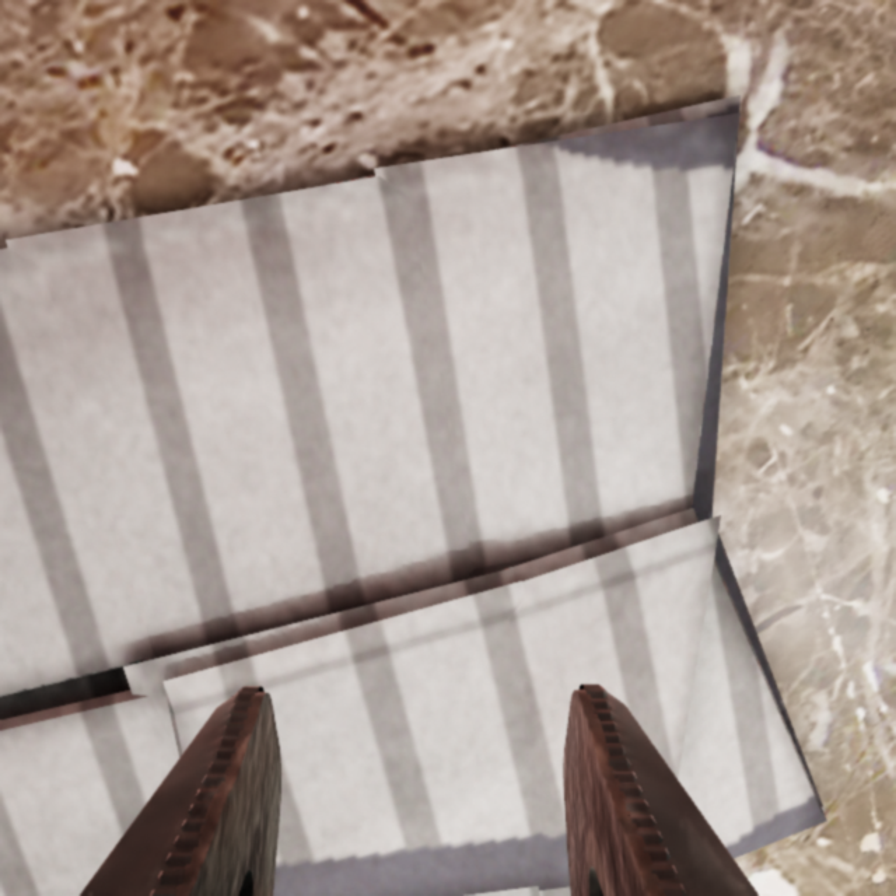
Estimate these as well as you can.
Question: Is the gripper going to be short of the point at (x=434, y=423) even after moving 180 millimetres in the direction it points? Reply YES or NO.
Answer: NO

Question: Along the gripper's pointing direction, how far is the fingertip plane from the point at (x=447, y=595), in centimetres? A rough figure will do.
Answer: 7 centimetres

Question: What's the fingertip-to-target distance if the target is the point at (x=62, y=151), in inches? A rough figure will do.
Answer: 5 inches

